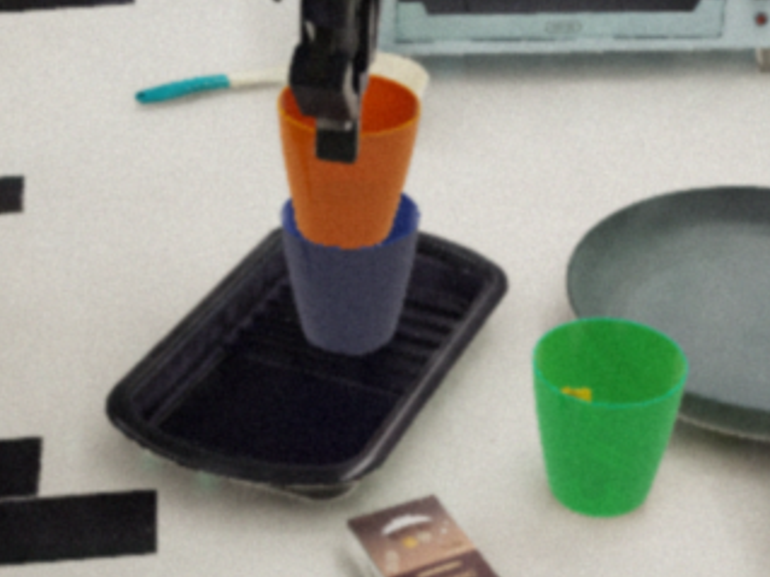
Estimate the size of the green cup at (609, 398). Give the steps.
Actual size: about 10.0 cm
Opposite edges: (609, 318), (609, 516)
Size in pixels = 516 - 318 = 198 px
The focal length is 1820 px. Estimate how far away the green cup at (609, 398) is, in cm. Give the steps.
Distance from the camera = focal length * actual size / size in pixels = 1820 * 10.0 / 198 = 91.9 cm
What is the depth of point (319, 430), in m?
0.970
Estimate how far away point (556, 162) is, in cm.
126.4
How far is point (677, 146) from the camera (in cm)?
129.7
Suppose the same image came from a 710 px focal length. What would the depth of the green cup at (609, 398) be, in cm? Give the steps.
Distance from the camera = focal length * actual size / size in pixels = 710 * 10.0 / 198 = 35.9 cm
